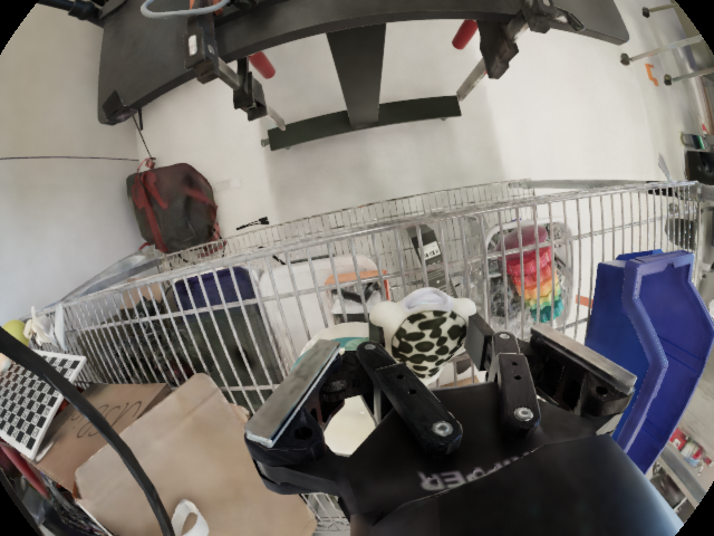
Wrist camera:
Seen from the camera, the rucksack at (161, 219) lies at a depth of 83 cm.
A string stretched from pixel (96, 216) to pixel (595, 369) would measure 116 cm.
Compared with pixel (561, 353), pixel (372, 9) is farther from the lens by 7 cm.
The distance from the camera to pixel (595, 369) is 8 cm.
Checking pixel (675, 302) against pixel (645, 124), the farther from the camera turns out to be pixel (645, 124).
